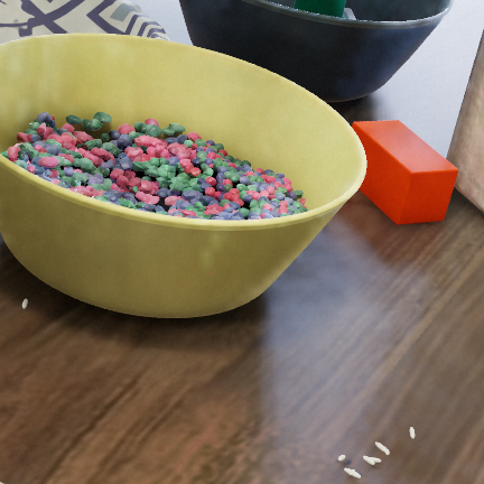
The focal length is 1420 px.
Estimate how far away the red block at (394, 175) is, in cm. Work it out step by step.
Actual size ≈ 4.1 cm
Edge pixels: (373, 201), (423, 141)
Size in pixels = √((423 - 373)² + (201 - 141)²) = 78 px
Distance from the camera = focal length × actual size / size in pixels = 1420 × 4.1 / 78 = 74.6 cm
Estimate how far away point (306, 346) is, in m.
0.60
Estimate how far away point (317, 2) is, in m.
0.80
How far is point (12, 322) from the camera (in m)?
0.57
